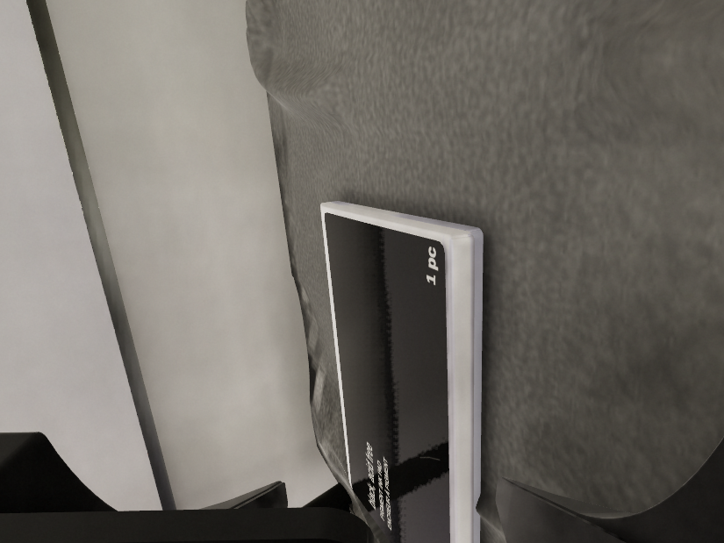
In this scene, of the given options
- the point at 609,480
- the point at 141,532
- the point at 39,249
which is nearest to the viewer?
the point at 141,532

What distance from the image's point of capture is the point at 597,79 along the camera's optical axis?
9.3 cm

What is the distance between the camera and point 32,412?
290mm

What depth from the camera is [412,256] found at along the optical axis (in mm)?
161

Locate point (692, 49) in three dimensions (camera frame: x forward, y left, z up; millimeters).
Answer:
(72, -61, 41)

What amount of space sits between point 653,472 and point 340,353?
6.53 inches

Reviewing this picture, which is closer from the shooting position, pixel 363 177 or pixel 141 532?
pixel 141 532

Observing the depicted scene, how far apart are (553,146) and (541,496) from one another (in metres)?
0.098

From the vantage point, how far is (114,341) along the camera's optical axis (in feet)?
1.000

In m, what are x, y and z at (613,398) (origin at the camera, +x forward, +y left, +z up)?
(0.118, -0.075, -0.038)

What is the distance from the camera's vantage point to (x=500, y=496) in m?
0.141

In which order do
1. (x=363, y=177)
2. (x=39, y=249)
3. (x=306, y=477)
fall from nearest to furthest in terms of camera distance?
(x=363, y=177)
(x=39, y=249)
(x=306, y=477)

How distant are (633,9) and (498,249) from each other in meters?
0.078

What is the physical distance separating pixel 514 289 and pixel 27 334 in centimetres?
29.9

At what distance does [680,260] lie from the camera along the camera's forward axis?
95mm

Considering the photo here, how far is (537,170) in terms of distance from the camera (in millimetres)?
125

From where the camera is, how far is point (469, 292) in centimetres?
14.7

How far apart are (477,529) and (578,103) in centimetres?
18.2

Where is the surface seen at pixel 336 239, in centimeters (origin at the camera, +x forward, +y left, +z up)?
(21.9, 1.3, 1.7)

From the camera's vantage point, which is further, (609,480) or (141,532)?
(609,480)

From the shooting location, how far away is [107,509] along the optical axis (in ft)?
0.210

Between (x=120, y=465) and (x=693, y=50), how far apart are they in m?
0.391

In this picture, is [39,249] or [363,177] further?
[39,249]
